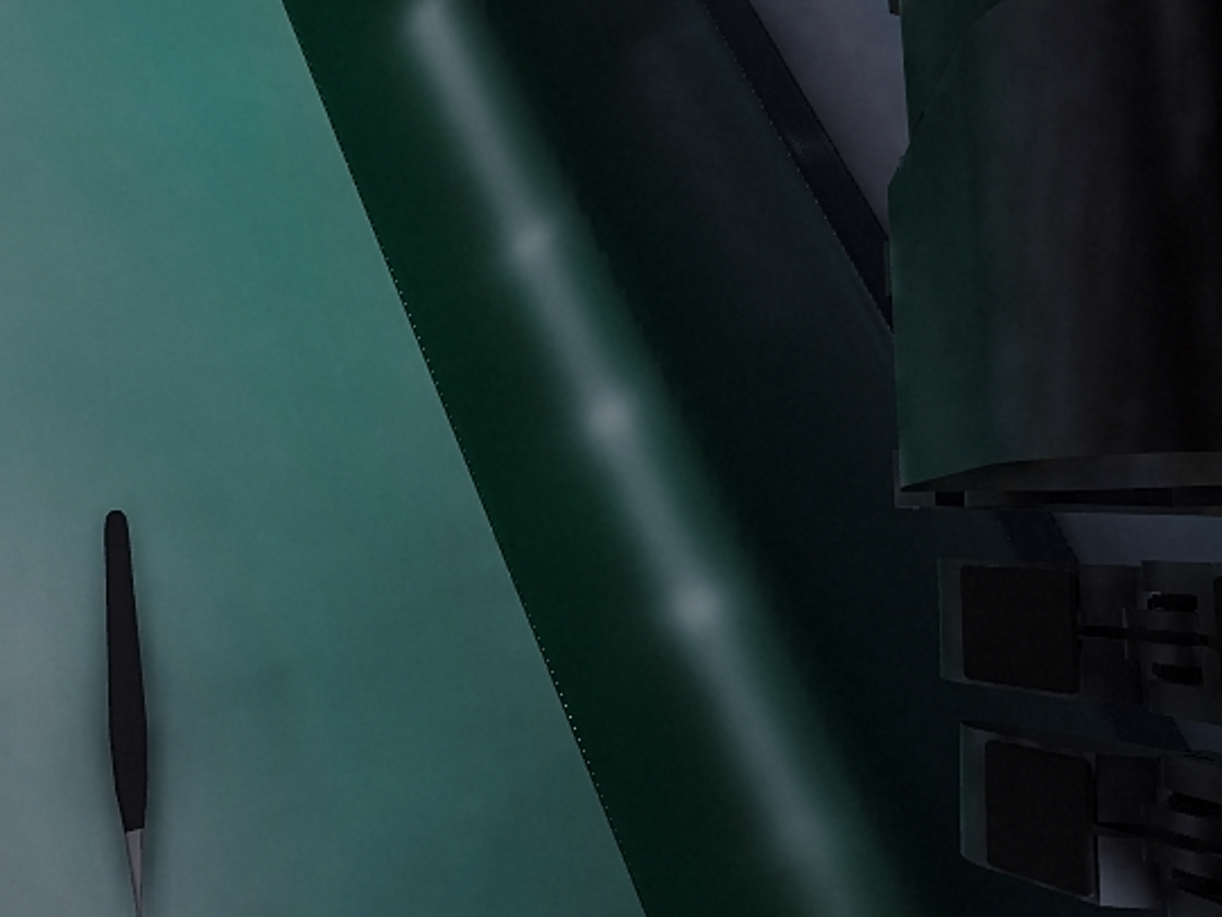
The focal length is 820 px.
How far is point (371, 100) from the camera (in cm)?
39.6
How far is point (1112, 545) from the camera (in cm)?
48.3
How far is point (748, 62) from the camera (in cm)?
54.3
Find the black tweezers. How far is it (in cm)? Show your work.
Position in the image: (132, 737)
Endpoints: (122, 513), (131, 882)
Size in the image = √((131 − 122)² + (882 − 513)²) = 369 px
True size ≈ 10.8 cm
Distance = focal length × true size ÷ size in the image = 820 × 10.8 ÷ 369 = 24.0 cm
